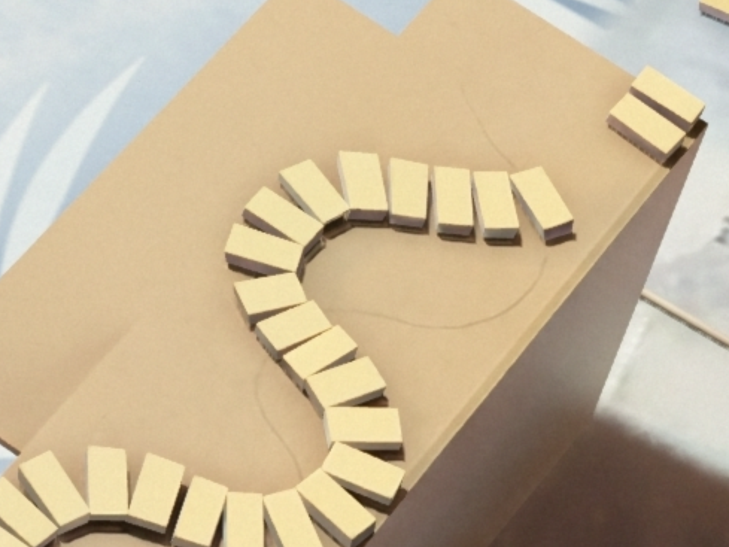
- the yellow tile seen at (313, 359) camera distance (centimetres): 110.5
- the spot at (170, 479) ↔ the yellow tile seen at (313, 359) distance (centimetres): 5.5
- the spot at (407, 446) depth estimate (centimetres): 110.2
